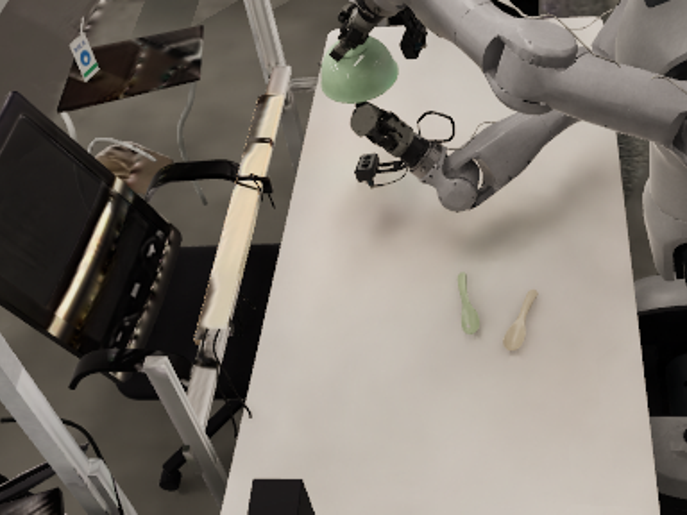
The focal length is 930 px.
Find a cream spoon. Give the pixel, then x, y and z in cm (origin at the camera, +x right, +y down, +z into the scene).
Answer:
(516,328), at (32.7, 13.4, 176.2)

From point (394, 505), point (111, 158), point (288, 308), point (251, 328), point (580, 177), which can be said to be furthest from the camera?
point (111, 158)

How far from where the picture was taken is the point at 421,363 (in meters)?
1.749

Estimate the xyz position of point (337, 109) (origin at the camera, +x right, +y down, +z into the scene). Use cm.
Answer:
(-1.5, -35.8, 227.1)

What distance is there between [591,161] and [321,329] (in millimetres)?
712

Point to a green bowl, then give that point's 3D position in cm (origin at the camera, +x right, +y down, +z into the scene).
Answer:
(355,84), at (2.1, -31.7, 171.6)

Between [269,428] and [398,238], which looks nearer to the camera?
[269,428]

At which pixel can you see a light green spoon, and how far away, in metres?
(469,319), 1.798 metres

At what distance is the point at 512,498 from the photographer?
5.074 feet

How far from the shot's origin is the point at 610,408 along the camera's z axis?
5.345 ft

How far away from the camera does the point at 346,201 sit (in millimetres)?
2061

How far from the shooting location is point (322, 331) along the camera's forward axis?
1.832 metres

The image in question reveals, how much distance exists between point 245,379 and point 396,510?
0.657 m

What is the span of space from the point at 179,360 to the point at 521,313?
0.695 m

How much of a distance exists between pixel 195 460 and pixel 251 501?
3.584 ft

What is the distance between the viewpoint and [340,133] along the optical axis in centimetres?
221.3

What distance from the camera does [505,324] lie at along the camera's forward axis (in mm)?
1780

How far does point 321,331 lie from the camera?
1833 millimetres

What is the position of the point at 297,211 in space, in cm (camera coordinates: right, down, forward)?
(-10.0, -10.0, 206.0)

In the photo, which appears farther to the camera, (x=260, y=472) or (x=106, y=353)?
(x=106, y=353)
